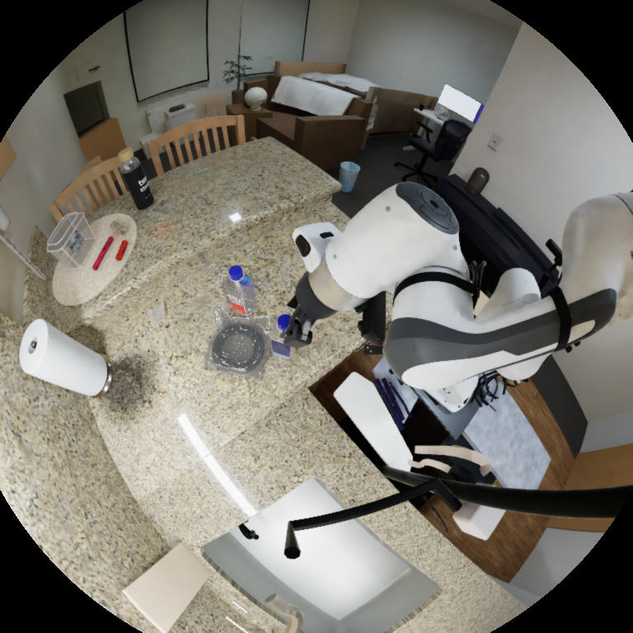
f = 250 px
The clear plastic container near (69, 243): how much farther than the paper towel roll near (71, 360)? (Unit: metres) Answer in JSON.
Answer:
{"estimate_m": 0.084}
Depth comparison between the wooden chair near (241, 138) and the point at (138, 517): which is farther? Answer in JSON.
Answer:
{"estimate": "wooden chair near (241, 138)"}
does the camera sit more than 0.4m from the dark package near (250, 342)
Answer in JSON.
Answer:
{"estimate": true}
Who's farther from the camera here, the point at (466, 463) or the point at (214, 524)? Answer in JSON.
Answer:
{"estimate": "point at (466, 463)"}
